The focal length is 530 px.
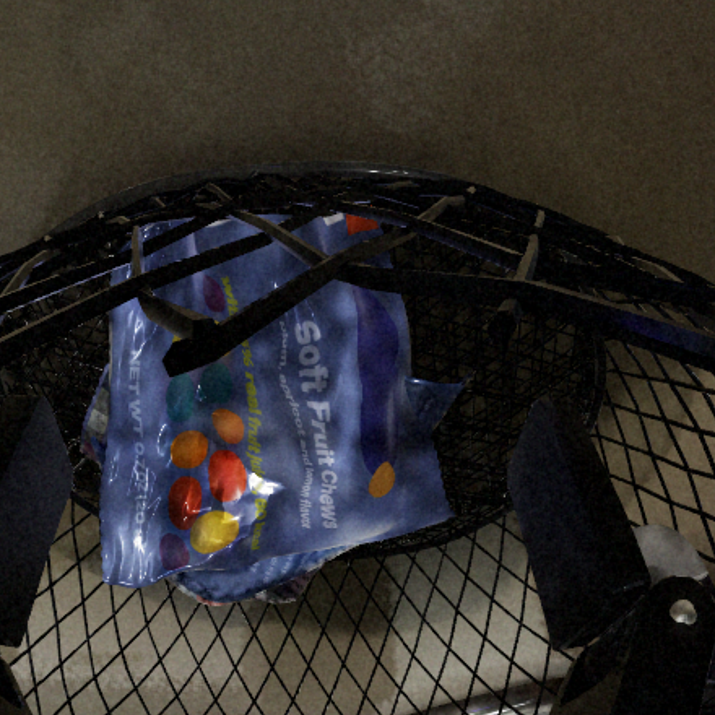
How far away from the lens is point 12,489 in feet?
0.214

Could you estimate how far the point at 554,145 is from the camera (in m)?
0.089

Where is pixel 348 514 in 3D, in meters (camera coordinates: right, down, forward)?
(-0.001, 0.028, 0.091)

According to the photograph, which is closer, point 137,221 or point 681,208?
point 137,221

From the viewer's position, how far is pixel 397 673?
25.9cm

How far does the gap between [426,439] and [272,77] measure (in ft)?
0.232

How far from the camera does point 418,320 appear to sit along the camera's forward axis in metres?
0.107

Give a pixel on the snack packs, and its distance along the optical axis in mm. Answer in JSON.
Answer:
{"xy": [439, 402], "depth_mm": 98}

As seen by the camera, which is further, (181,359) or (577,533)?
(577,533)

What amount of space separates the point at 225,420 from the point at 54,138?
5.9cm

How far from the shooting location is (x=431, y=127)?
0.279ft

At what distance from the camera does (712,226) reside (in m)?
0.102

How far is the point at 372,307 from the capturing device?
87mm

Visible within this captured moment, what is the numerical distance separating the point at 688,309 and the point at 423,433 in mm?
78

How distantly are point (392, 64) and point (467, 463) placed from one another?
0.103 metres

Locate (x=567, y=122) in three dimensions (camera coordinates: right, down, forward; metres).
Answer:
(0.040, -0.042, 0.086)

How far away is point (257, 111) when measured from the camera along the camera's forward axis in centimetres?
8.0

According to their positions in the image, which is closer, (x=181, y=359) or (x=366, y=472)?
(x=181, y=359)
